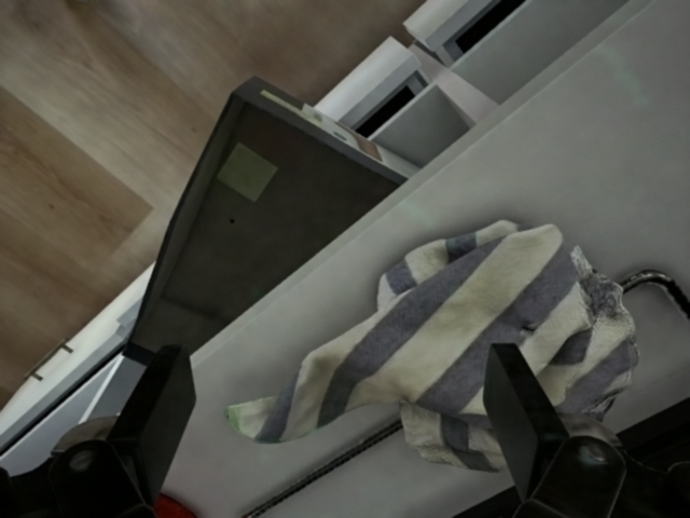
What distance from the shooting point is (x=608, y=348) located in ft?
1.000

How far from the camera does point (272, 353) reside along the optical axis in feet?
1.276

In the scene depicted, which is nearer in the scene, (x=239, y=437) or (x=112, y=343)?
(x=239, y=437)

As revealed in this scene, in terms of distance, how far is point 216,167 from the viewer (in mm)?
519

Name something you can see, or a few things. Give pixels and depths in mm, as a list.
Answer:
- note [246, 173]: 522 mm
- striped towel [492, 282]: 282 mm

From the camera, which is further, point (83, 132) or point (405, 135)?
point (83, 132)

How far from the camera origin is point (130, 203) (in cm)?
97.4

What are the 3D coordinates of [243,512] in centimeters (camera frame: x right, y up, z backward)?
(-10.4, -25.8, -48.9)

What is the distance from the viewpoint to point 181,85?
33.99 inches

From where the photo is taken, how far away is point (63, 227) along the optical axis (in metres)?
0.999

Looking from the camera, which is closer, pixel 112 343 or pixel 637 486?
pixel 637 486

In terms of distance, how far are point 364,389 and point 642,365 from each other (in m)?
0.237

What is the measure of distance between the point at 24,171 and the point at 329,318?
0.865 metres

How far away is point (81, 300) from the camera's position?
3.572 ft

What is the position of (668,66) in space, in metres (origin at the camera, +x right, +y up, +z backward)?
(0.192, 0.114, -0.284)

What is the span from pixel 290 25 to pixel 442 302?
0.693 meters

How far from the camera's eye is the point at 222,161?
517mm

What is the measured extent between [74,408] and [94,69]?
1.886 feet
